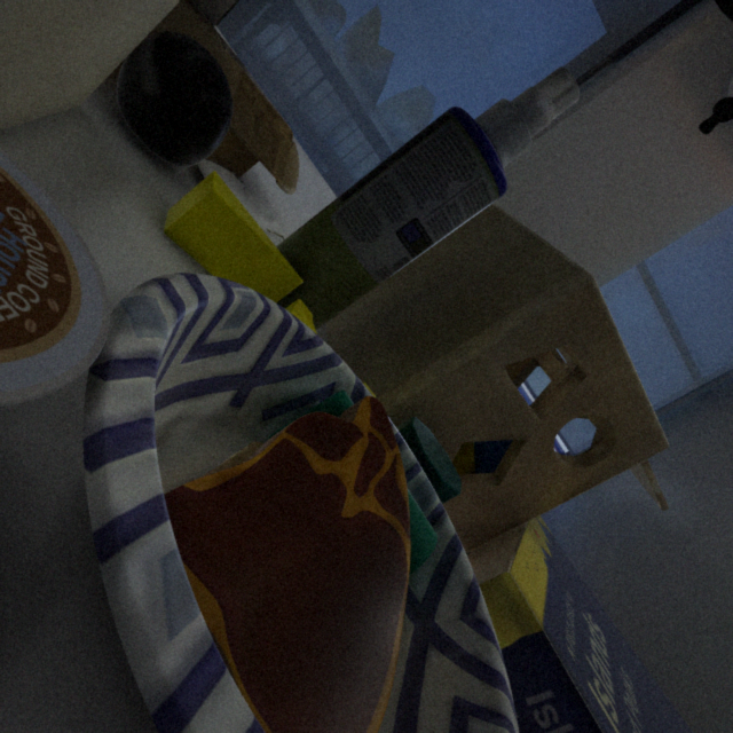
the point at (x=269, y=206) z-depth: 401 millimeters
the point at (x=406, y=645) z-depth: 148 millimeters
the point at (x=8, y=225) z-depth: 60 millimeters
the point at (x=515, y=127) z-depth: 222 millimeters
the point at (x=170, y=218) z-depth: 206 millimeters
